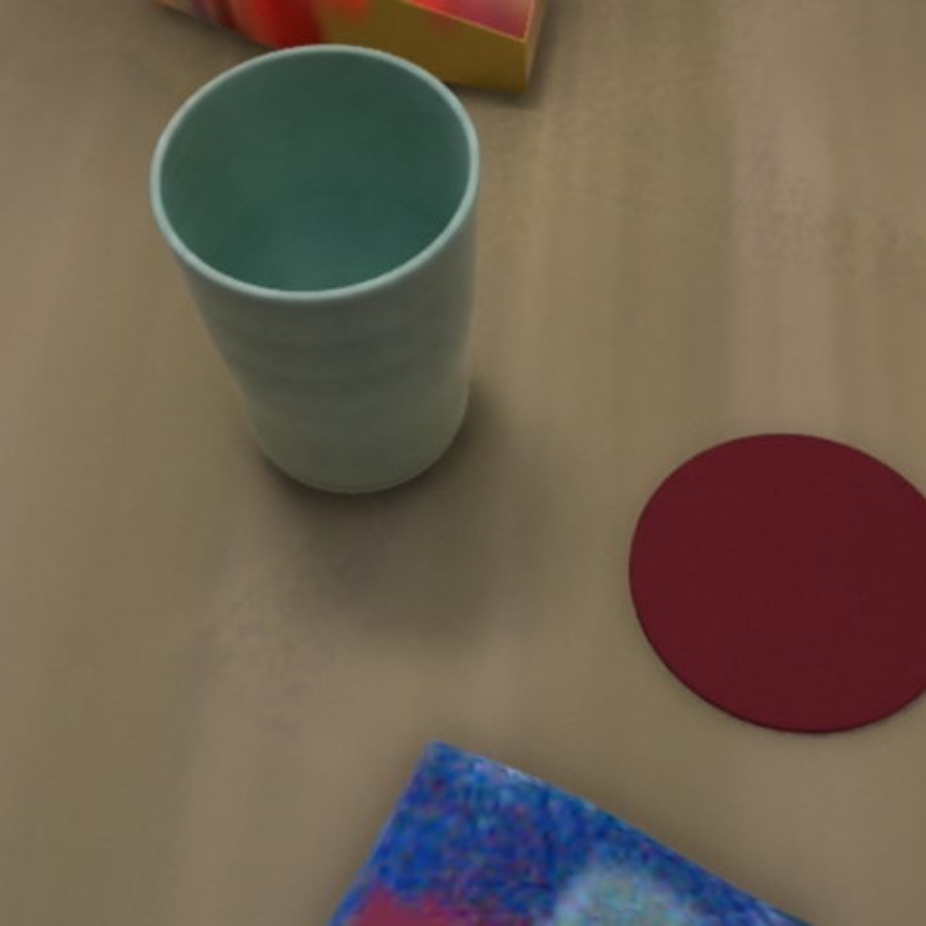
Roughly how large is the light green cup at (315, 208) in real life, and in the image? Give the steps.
Physical size: about 12.3 cm
Edge pixels: (315, 44), (315, 488)
Apparent size = 488 - 44 = 444 px
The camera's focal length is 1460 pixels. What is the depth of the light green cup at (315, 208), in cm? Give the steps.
Distance = focal length * physical size / apparent size = 1460 * 12.3 / 444 = 40.4 cm
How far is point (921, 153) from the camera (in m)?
0.484
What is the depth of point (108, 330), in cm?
46.7
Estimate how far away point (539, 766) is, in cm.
38.8
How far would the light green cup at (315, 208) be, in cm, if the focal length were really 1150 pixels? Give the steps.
Distance = focal length * physical size / apparent size = 1150 * 12.3 / 444 = 31.9 cm
